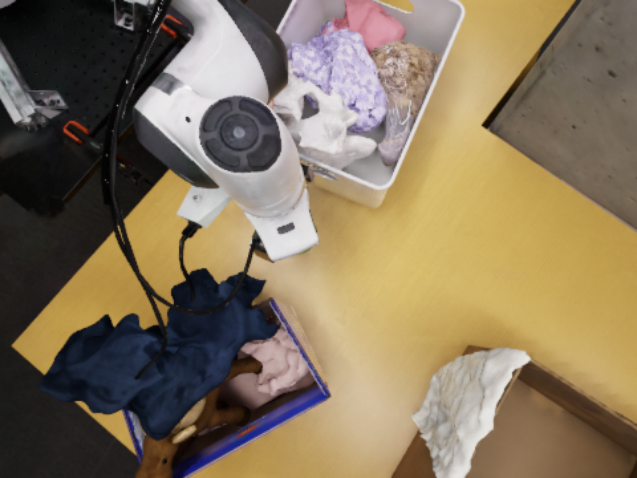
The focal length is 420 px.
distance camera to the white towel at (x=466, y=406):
54.1 centimetres.
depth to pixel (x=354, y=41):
75.2 centimetres.
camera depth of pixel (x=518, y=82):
157.7 centimetres.
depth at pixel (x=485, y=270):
80.5 centimetres.
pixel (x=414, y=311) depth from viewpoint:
80.0 centimetres.
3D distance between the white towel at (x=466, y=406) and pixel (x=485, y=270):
33.6 centimetres.
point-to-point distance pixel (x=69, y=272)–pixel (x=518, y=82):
183.6 centimetres.
